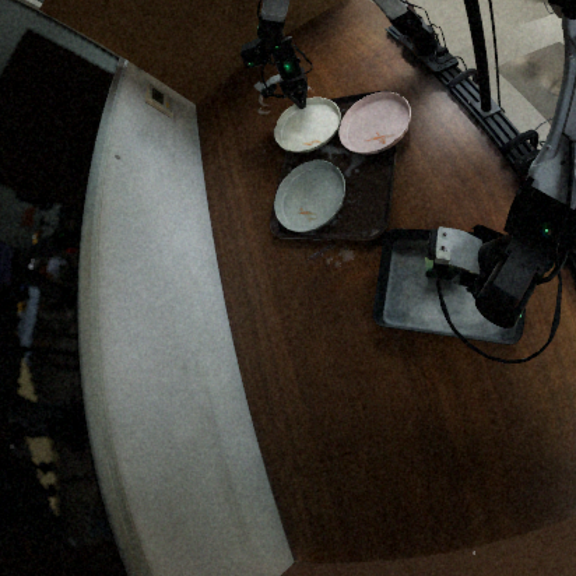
Which lies at a shorter distance from the camera: the spot at (168, 220) or the spot at (189, 148)? Use a full sentence.
Weighing the spot at (168, 220) against the spot at (189, 148) for camera distance, the nearer is the spot at (168, 220).

Of the pale blue-green plate seen at (318, 207) and the spot at (125, 285), is the latter farther from the camera? Yes or no?
No.

Camera distance of the pale pink plate seen at (383, 115) in centimetres? Use a full sentence.
In this image, the depth of the pale pink plate seen at (383, 115) is roughly 65.5 centimeters.

closer to camera: the spot at (411, 210) or the spot at (513, 320)? Use a full sentence.
For the spot at (411, 210) versus the spot at (513, 320), closer to the camera is the spot at (513, 320).

Estimate how far from the lens the spot at (371, 104) is. Measure in centimetres. Use a full sentence.
From where the picture was taken, the spot at (371, 104) is about 68.6 centimeters away.

Would you say the spot at (313, 95) lies more than 40 centimeters from where the camera is? Yes or no?
Yes.

I'm wondering how far the pale pink plate seen at (383, 115) is from the spot at (189, 148). Measure in centimetres. Use a full sentence.
From the spot at (189, 148) to the pale pink plate seen at (383, 115) it is 65.7 centimeters.

